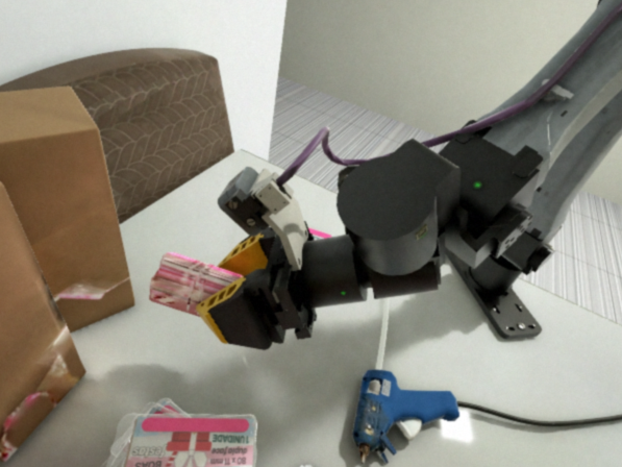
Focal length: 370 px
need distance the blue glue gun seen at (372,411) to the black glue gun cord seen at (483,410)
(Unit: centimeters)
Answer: 14.4 cm
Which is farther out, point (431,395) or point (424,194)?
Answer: point (431,395)
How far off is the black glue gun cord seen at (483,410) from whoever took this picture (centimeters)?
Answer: 43.8 cm
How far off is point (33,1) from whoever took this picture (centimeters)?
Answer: 46.9 cm
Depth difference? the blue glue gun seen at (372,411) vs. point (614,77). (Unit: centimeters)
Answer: 12.2 cm
